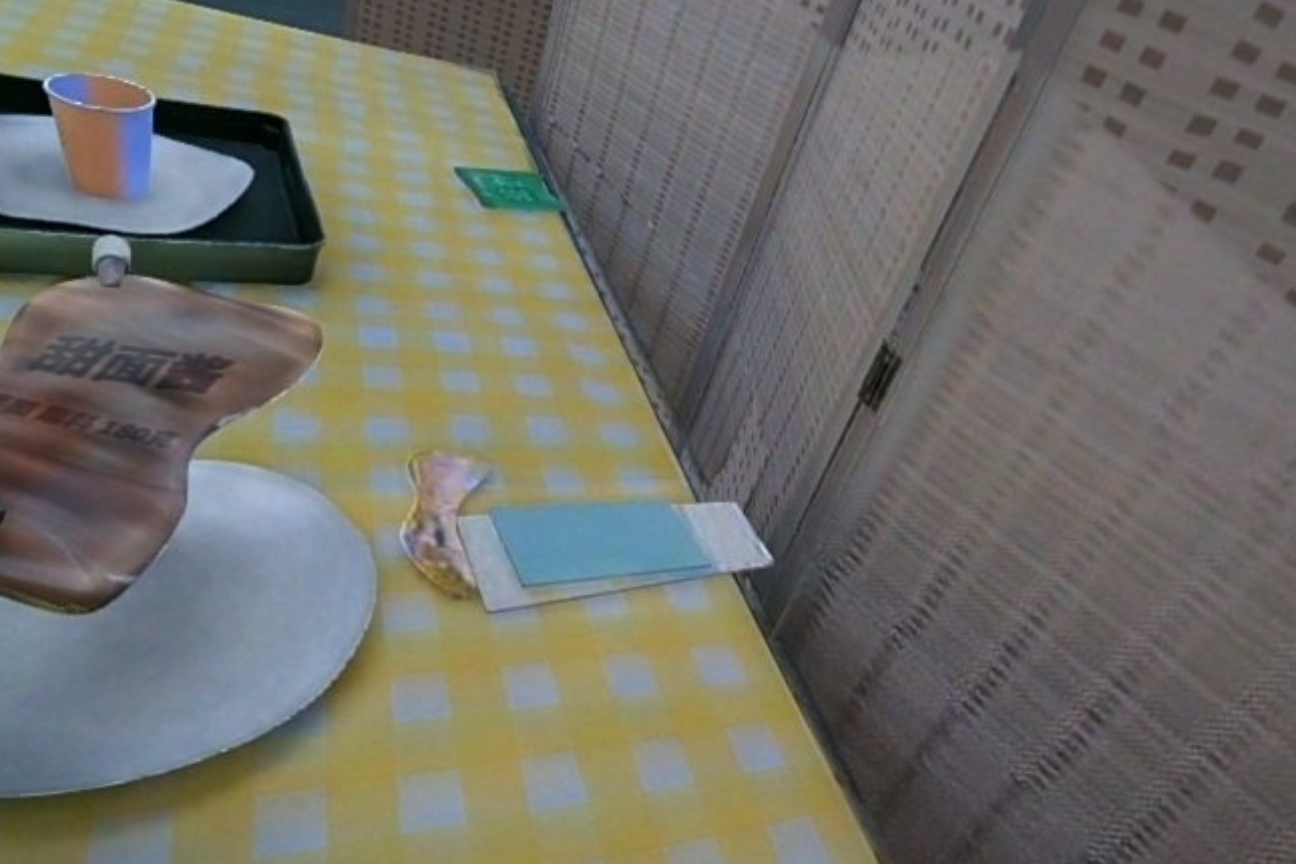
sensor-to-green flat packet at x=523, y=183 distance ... 98.7 cm
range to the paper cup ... 64.5 cm
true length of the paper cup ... 10.3 cm
